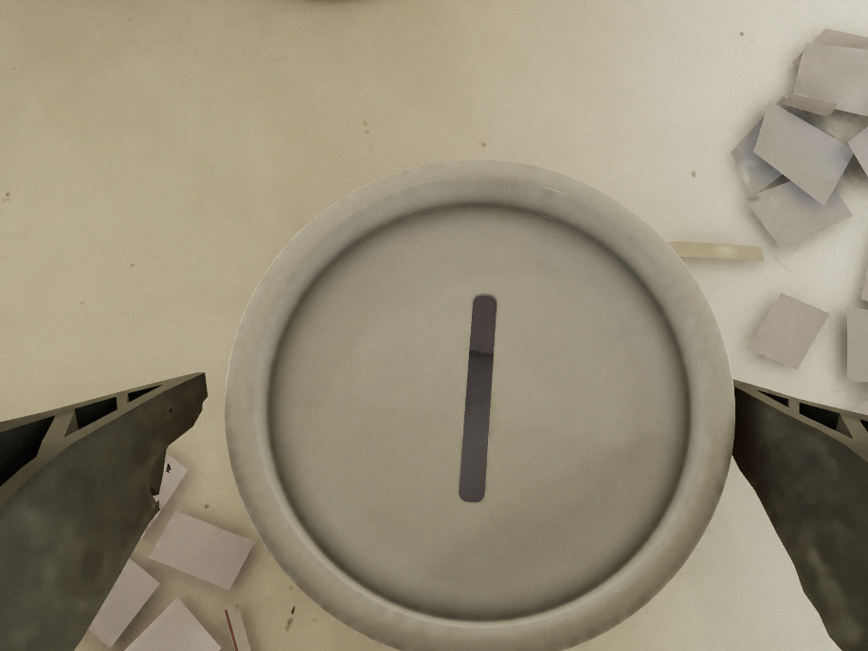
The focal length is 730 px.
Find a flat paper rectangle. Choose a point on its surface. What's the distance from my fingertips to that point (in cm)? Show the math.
Where the fingertips would meet: at (459, 386), depth ≈ 11.9 cm
Flat paper rectangle: at (183, 552), depth ≈ 19.3 cm
Forward = object depth − fingertip depth = 19.3 − 11.9 = 7.4 cm
Right of the fingertips ≈ -7.3 cm
Down from the fingertips ≈ 5.2 cm
Distance = √(forward² + right² + down²) = √(7.4² + (-7.3)² + 5.2²) = 11.6 cm
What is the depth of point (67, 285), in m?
0.220
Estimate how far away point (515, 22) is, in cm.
25.4
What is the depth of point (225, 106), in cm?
24.2
